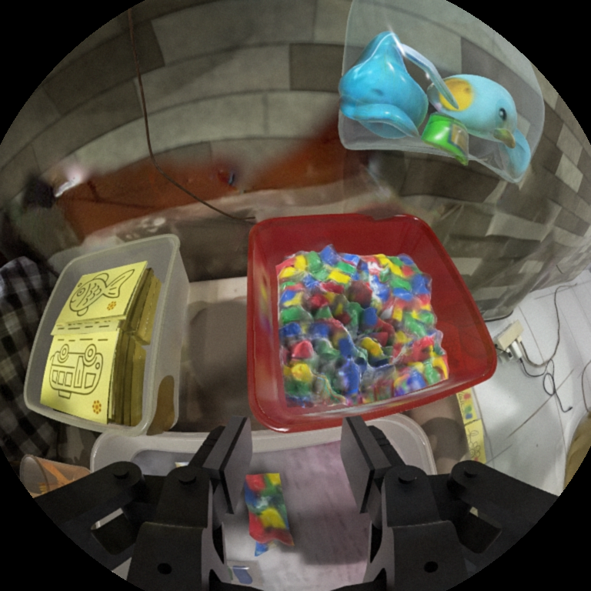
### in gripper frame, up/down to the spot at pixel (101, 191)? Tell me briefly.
Approximately 181 mm up.

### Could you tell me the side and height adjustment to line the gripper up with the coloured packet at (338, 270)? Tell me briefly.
Adjust 44 mm to the right and 88 mm up.

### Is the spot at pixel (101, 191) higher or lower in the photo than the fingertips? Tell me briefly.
In the photo, the spot at pixel (101, 191) appears higher than the fingertips.

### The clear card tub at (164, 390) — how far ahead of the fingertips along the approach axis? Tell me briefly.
Close to 68 mm.

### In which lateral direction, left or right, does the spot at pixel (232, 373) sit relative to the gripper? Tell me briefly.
Left.

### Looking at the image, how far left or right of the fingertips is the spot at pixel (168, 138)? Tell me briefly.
That's 140 mm to the left.

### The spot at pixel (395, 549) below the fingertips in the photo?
Yes.

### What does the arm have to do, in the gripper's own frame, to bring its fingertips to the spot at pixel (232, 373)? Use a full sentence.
The gripper should go 60 mm to the left, 11 mm down and 121 mm forward.

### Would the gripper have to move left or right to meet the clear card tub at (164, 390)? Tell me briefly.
From what I can see, left.

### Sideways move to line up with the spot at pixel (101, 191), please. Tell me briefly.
Maybe 225 mm to the left.

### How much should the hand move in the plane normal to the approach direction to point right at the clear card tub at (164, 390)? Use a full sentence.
The gripper should go 102 mm to the left and 13 mm down.

